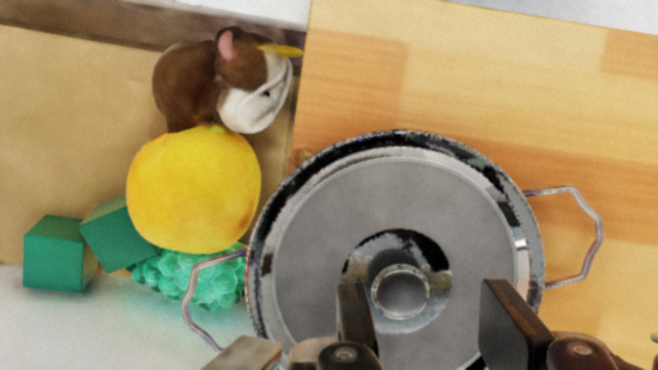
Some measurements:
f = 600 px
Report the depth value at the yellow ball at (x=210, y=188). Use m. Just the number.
0.256

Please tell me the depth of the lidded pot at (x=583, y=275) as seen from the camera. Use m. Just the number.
0.207

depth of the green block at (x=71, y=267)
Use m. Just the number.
0.304

